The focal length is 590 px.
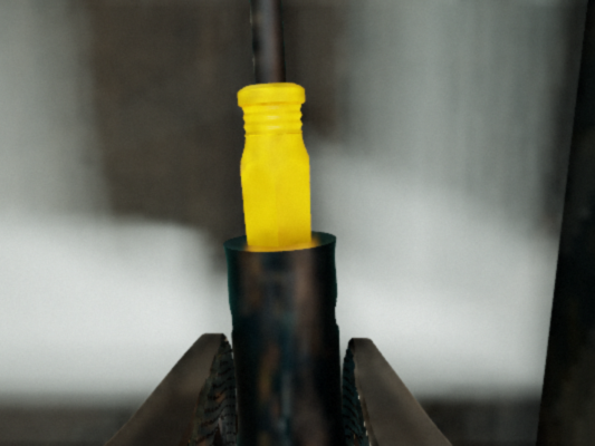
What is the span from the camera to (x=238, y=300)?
0.09 meters

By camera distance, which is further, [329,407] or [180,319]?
[180,319]

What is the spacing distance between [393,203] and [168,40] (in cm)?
5.5

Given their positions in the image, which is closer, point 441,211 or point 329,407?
point 329,407

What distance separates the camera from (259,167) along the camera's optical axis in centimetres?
8.7

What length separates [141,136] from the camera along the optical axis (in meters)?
0.12

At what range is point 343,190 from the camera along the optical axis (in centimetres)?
12.0

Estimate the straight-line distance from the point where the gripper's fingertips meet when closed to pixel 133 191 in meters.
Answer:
0.05

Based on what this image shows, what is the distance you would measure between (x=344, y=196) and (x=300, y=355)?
0.04m

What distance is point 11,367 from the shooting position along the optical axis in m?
0.13

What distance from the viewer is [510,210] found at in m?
0.12

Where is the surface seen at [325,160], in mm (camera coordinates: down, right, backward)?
(-13, 6, -119)

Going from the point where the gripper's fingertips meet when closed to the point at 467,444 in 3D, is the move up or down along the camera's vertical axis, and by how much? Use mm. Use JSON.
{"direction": "down", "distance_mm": 29}

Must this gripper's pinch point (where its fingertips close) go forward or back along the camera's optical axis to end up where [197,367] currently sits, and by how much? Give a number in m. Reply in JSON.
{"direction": "back", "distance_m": 0.018}

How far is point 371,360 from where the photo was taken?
0.287ft

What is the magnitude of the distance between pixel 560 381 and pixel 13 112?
0.411 feet

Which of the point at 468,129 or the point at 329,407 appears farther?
the point at 468,129

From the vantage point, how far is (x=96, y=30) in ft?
0.36

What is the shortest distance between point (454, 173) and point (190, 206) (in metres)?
0.05

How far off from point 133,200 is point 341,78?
0.160 feet

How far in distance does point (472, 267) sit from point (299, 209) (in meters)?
0.05

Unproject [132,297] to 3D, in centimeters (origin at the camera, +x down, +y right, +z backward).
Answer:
(1.6, -3.6, -12.8)

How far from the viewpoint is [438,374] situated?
0.13 metres

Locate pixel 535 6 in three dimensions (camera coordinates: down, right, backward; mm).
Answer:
(-40, 44, -110)

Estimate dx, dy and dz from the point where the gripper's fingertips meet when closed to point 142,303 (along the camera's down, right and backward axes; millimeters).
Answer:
(-5, -33, -30)
